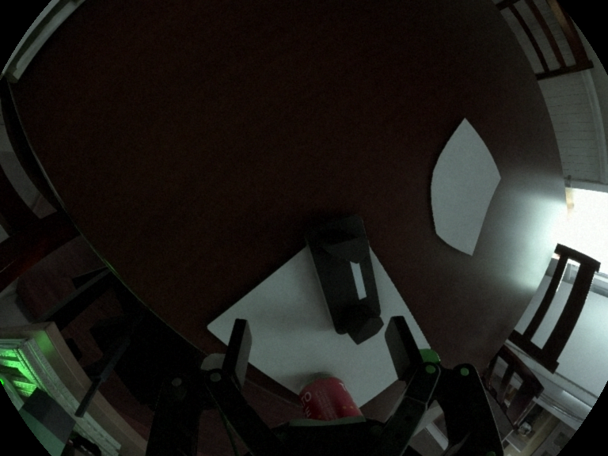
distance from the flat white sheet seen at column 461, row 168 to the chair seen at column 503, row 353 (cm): 72.5
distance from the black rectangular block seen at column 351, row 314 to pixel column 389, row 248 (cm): 9.3
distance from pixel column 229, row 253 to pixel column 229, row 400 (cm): 16.6
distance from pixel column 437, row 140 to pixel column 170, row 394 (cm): 36.0
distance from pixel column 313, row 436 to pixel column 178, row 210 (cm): 21.5
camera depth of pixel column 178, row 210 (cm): 20.9
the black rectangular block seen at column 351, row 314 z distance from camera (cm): 24.5
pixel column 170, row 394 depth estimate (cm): 7.2
